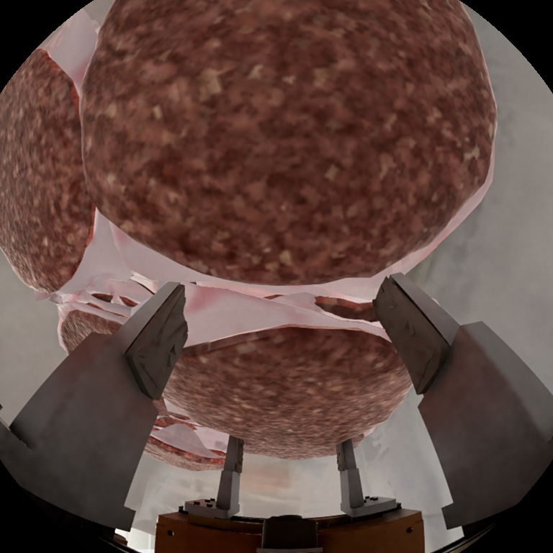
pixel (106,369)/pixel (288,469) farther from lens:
pixel (288,469)
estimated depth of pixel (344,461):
4.2 in
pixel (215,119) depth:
1.4 in
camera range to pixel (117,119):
1.3 in
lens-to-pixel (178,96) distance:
1.3 in
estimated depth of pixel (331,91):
1.3 in
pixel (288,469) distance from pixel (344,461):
6.4 in
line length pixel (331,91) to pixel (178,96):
1.2 in
